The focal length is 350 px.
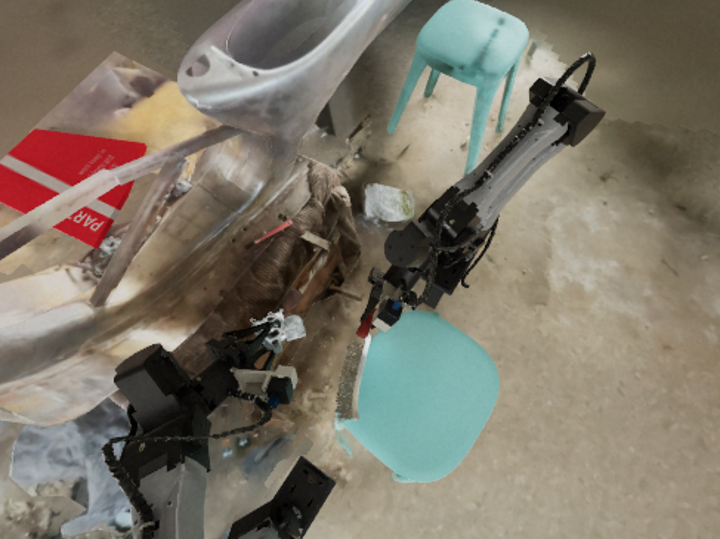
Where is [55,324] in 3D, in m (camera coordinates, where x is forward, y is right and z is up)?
(0.562, -0.478, -0.087)

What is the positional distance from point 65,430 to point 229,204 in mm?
605

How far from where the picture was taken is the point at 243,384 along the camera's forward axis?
0.516 m

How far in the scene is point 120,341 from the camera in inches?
26.45

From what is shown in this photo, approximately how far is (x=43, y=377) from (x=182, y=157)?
397 mm

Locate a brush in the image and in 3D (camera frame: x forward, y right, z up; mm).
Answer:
[355, 372], at (624, -7, -187)

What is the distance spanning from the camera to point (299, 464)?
664mm

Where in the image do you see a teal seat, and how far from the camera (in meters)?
[470,49], 1.136 meters

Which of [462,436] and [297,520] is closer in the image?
[297,520]

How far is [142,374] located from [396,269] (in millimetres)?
400

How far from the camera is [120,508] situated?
0.861 metres

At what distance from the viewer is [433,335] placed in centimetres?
75.9

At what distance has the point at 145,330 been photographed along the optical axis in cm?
71.7

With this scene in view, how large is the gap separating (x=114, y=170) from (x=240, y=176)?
27.9 cm

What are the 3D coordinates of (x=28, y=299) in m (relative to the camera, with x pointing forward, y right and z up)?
(0.634, -0.584, -0.054)

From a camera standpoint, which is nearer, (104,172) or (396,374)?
(104,172)

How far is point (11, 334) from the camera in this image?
1.624ft

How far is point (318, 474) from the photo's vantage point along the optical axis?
648 millimetres

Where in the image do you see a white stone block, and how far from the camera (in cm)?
(392, 208), 129.2 cm

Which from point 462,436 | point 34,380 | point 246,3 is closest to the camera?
point 34,380
